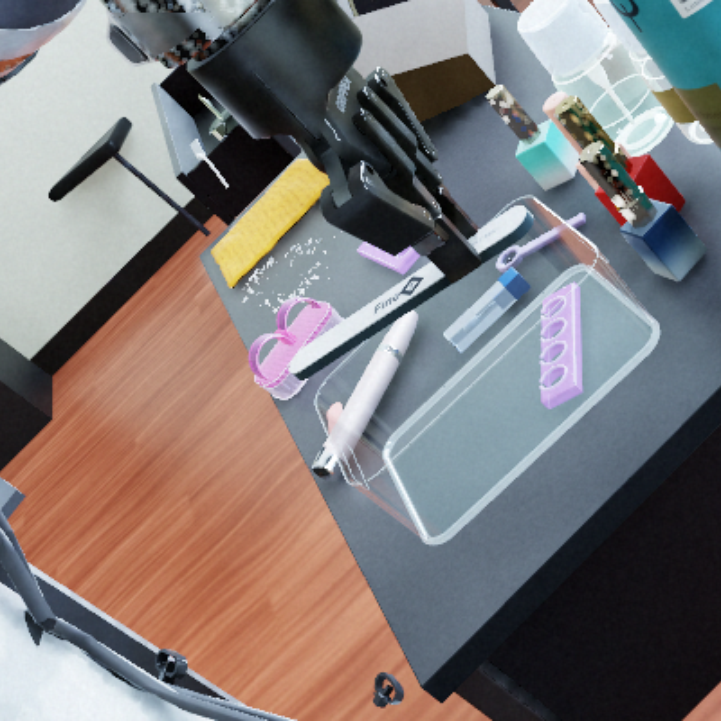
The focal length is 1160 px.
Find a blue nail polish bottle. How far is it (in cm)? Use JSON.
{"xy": [675, 253], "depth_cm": 64.5}
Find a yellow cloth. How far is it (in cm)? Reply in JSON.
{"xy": [292, 195], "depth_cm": 117.8}
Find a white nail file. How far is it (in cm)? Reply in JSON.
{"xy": [419, 283], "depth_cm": 64.3}
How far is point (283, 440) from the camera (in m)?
2.572
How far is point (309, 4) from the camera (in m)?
0.533
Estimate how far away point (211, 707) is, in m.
0.353
